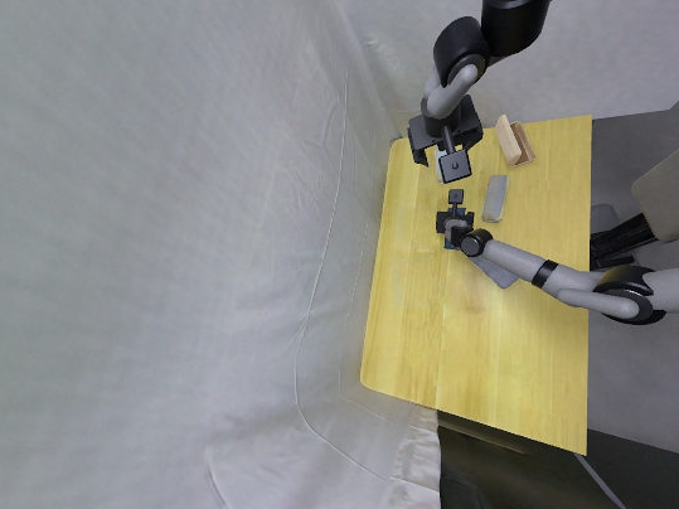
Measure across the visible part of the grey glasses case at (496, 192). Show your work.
True size: about 16.5 cm
Endpoints: (490, 222), (500, 175)
Size in pixels = sqrt((500 - 490)^2 + (222 - 175)^2) = 48 px
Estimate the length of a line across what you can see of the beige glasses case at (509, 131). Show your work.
True size: about 18.1 cm
Endpoints: (502, 114), (524, 165)
Size in pixels = sqrt((524 - 502)^2 + (165 - 114)^2) = 56 px
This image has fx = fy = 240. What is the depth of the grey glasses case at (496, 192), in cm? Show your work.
Depth = focal length * true size / size in pixels = 240 * 16.5 / 48 = 82.5 cm
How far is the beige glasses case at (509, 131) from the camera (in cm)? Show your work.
Depth = focal length * true size / size in pixels = 240 * 18.1 / 56 = 77.6 cm
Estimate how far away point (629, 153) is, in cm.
130.4
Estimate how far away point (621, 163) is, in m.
1.308
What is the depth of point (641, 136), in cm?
129.7
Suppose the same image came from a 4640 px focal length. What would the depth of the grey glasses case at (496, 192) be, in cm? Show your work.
Depth = focal length * true size / size in pixels = 4640 * 16.5 / 48 = 1595.0 cm
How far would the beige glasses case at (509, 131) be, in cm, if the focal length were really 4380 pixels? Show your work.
Depth = focal length * true size / size in pixels = 4380 * 18.1 / 56 = 1415.7 cm
